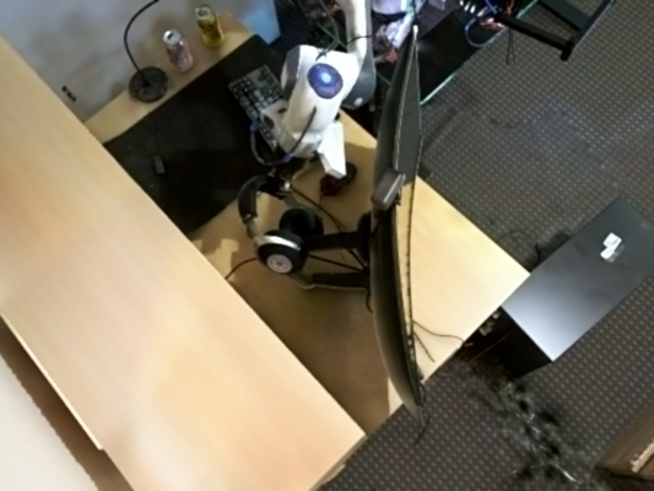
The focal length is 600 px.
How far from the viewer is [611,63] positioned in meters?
2.573

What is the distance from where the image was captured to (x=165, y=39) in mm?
1712

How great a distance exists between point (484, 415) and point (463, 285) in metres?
0.842

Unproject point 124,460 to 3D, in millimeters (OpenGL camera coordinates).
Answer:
(-247, -263, -724)

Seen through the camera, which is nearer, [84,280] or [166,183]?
[84,280]

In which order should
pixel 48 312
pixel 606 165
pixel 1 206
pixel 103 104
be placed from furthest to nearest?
pixel 606 165 > pixel 103 104 > pixel 1 206 > pixel 48 312

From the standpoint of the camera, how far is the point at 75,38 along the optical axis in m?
1.951

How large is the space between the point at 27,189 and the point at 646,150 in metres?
2.356

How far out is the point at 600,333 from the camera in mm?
2219

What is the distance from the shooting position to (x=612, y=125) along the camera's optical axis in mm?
2480

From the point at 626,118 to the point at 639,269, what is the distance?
93.5 centimetres

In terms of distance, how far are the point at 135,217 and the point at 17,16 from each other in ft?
4.266

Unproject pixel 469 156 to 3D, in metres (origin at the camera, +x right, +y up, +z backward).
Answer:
(0.592, 0.370, -2.492)

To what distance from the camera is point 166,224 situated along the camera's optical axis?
0.819 metres

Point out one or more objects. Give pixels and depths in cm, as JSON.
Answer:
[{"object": "pink soda can", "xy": [180, 58], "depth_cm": 175.1}, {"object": "black desk lamp", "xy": [151, 90], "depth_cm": 177.7}, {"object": "yellow-green soda can", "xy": [214, 32], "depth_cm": 178.0}, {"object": "black headset", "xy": [284, 249], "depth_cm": 120.0}, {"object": "black monitor", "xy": [396, 114], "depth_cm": 111.5}]

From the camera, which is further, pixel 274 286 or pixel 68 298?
pixel 274 286

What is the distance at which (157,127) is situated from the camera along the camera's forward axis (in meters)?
1.753

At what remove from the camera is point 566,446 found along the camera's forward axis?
6.912ft
